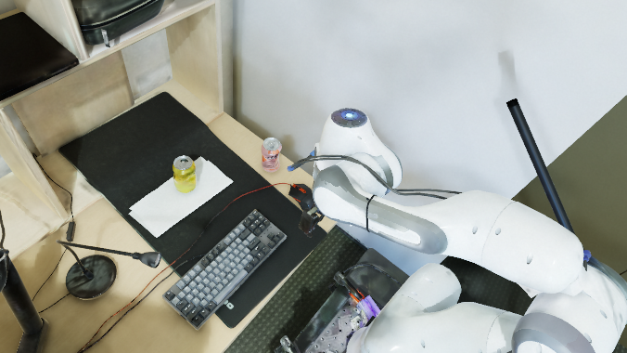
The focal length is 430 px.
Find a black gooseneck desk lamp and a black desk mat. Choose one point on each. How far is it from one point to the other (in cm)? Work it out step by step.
Black gooseneck desk lamp: at (87, 281), depth: about 113.1 cm
Black desk mat: at (145, 152), depth: about 139.0 cm
Gap across the image: about 34.5 cm
Depth gap = 139.0 - 113.1 = 25.9 cm
Total distance = sqrt(gap across the image^2 + depth gap^2) = sqrt(34.5^2 + 25.9^2) = 43.1 cm
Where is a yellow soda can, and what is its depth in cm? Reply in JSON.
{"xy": [185, 178], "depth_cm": 128.6}
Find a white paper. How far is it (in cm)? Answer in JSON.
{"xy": [177, 204], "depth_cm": 132.3}
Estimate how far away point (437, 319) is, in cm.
76.7
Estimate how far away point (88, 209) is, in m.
1.27
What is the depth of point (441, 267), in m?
0.90
